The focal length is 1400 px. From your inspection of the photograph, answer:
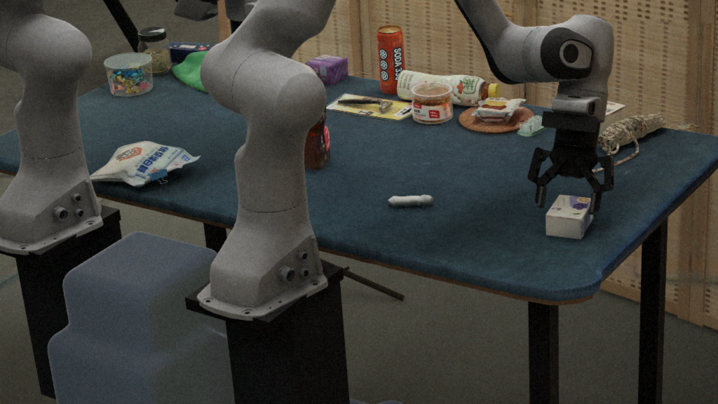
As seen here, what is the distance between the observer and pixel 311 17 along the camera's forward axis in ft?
6.988

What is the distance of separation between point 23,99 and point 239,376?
60.8 centimetres

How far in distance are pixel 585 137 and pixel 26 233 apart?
98.7cm

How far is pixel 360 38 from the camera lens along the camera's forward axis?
3.888m

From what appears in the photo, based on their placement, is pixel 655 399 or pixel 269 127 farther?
pixel 655 399

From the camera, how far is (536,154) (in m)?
2.452

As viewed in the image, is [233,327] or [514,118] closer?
[233,327]

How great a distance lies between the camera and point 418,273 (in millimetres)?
2396

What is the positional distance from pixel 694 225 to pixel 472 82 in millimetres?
804

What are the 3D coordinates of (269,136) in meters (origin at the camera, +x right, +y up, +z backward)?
(-0.136, 0.100, -2.127)

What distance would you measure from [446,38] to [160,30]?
831 mm

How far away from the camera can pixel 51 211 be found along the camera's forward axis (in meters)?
2.473

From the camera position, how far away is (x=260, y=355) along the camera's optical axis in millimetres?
2319

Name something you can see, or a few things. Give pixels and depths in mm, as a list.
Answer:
- white sugar bag (139,159): 2722 mm
- green brush (532,123): 2818 mm
- white wrapped snack (500,111): 2860 mm

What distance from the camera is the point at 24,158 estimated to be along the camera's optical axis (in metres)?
2.494

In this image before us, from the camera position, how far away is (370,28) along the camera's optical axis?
3.862 metres

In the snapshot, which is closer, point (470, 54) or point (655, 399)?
point (655, 399)

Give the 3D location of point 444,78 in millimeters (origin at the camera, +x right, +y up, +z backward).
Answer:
(182, 262, -2985)
